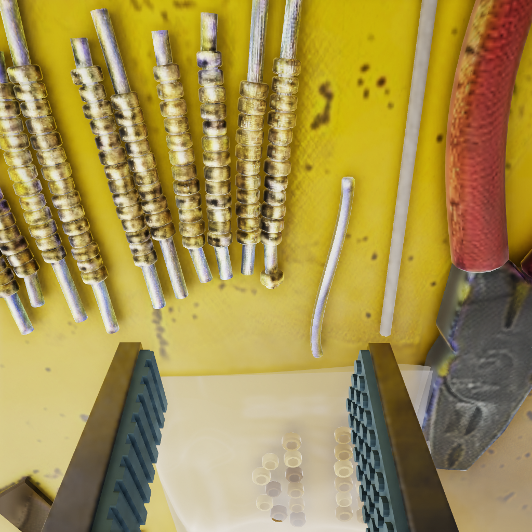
Query: How much left-right adjustment before the fingers are lined up with the spot at pixel (509, 384) in inches? Round it.
Result: Just about 3 inches right.
Query: What's the approach-axis offset to the spot at pixel (26, 287) from the fingertips in inches? Round it.
Result: About 1 inch.
Query: Going 2 inches along the direction the fingers point: short of the finished ringed rod at (222, 222) still? (yes/no)
Result: No.
Query: What's nearer the fingertips, the red handled pliers at (488, 309) or the bent grey rod at (315, 348)?
Result: The bent grey rod sits closer.
Query: Tell me the sideways distance I'd have to cover to line up with the spot at pixel (492, 240). [inches] Round it.
Result: About 2 inches right.
